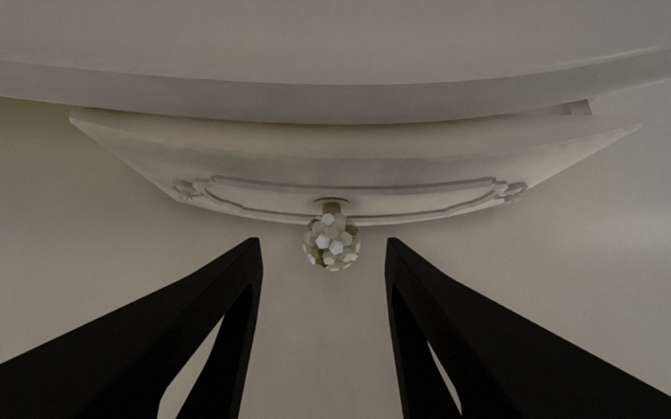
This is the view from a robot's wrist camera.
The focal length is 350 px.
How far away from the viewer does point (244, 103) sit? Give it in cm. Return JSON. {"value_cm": 8.7}
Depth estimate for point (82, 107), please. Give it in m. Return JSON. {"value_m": 0.106}
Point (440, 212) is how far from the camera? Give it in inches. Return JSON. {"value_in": 6.0}
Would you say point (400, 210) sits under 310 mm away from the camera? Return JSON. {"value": true}
